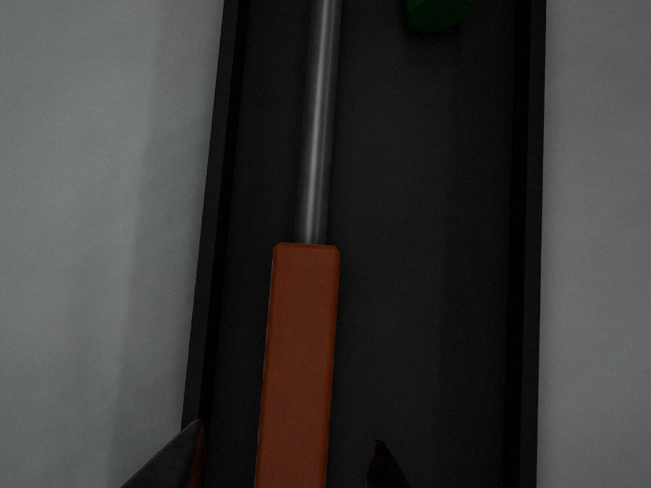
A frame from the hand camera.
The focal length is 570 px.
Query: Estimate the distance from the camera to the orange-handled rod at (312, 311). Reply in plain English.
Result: Relative to the camera, the orange-handled rod at (312, 311) sits at a depth of 132 mm.
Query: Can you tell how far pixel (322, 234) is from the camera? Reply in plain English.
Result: The camera is separated from pixel (322, 234) by 142 mm.
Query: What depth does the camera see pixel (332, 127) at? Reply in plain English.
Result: Pixel (332, 127) is at a depth of 146 mm.
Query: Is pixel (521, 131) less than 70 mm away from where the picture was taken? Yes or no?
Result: no
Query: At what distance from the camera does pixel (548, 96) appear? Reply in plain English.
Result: By my estimate, pixel (548, 96) is 162 mm from the camera.
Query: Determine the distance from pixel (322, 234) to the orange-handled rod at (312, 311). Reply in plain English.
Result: distance from pixel (322, 234) to the orange-handled rod at (312, 311) is roughly 21 mm
